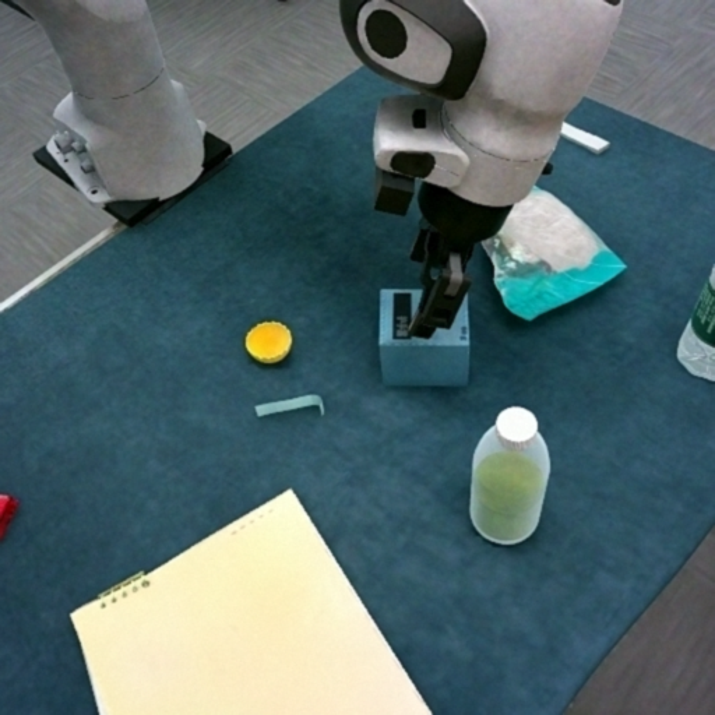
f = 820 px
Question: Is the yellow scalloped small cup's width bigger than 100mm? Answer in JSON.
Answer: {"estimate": false}

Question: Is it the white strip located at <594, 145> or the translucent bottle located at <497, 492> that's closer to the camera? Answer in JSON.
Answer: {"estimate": "translucent bottle"}

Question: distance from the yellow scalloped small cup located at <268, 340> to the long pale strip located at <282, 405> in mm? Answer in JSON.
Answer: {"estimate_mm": 89}

